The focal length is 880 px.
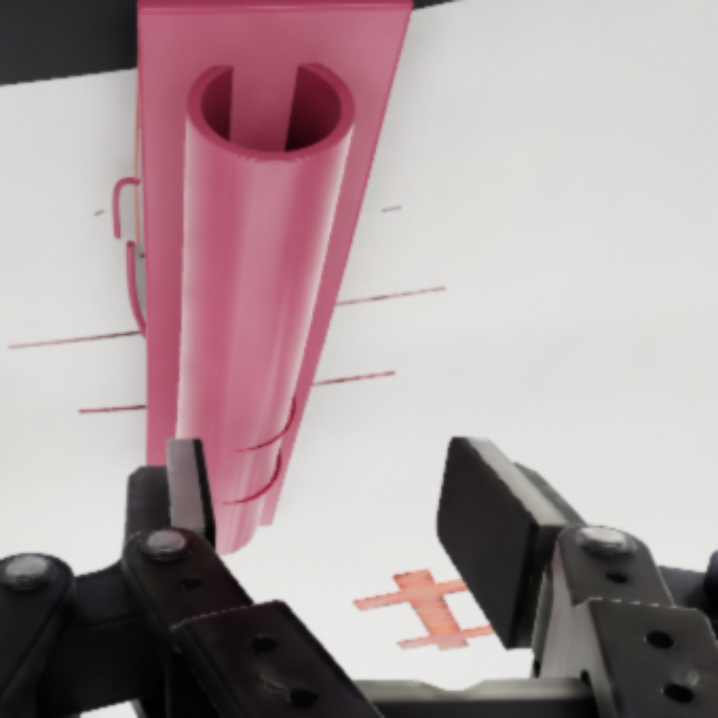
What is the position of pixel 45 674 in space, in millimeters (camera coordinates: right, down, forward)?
(-39, 40, 102)

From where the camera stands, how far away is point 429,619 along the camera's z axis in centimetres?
41.5

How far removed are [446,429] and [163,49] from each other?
158 millimetres

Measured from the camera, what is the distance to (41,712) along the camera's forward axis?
10.3cm

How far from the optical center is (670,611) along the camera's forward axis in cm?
10.3

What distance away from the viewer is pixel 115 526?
0.30m

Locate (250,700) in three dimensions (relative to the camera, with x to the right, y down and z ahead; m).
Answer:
(-0.010, 0.032, 0.079)

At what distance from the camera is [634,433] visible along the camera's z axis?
29.3 cm

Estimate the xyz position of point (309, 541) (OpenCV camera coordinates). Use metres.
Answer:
(-0.019, 0.069, 0.327)

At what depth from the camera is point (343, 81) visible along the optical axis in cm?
15.3

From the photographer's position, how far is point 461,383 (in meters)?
0.26

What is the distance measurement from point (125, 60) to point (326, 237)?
0.05 meters

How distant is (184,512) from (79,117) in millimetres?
81

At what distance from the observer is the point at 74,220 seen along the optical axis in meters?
0.18

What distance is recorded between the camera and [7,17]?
0.463 ft

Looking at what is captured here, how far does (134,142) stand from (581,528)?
10.6cm
